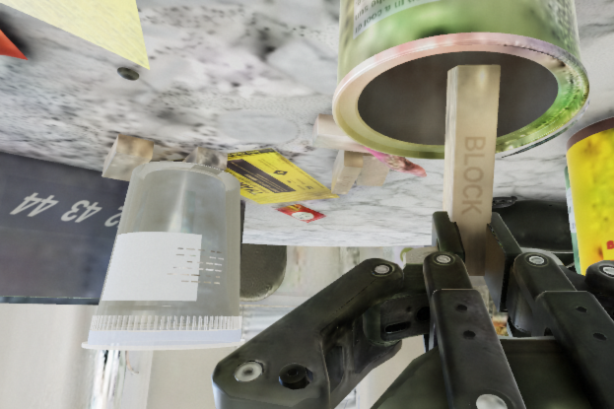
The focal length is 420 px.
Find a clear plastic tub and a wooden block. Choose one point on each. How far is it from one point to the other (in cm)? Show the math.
Clear plastic tub: pixel (170, 267), depth ≈ 30.4 cm
Wooden block: pixel (462, 90), depth ≈ 14.3 cm
Gap in the image plane ≈ 19.4 cm
Depth gap = 30.4 − 14.3 = 16.1 cm
Total distance = √(gap in the image plane² + depth gap²) = √(19.4² + 16.1²) = 25.2 cm
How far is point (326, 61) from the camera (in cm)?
22.6
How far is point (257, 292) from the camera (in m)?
1.834
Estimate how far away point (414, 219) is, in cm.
59.5
